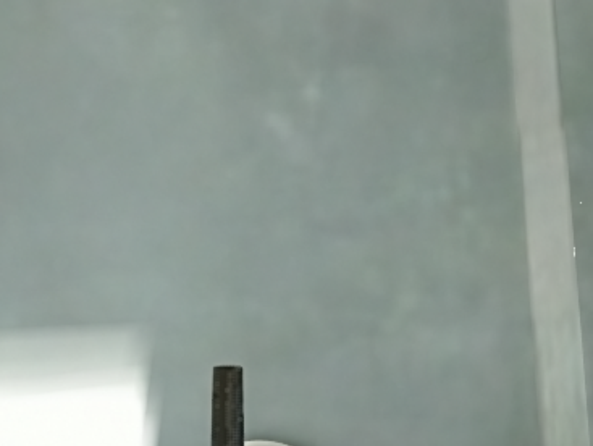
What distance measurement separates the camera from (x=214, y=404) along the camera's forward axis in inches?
6.96

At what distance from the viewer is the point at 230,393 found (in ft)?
0.576

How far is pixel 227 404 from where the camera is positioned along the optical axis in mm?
175

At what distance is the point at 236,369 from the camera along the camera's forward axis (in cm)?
17.7

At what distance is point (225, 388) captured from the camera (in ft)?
0.577

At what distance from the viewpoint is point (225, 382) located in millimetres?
176
